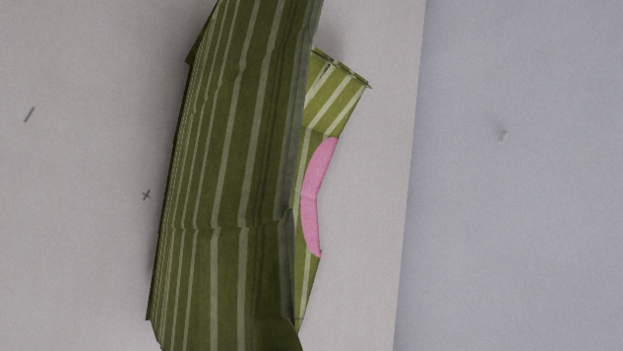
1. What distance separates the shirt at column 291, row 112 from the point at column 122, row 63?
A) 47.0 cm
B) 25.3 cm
B
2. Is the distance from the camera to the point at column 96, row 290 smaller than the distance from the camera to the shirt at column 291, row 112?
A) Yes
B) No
B
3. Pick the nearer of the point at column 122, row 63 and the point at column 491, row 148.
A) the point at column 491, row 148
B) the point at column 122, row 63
B
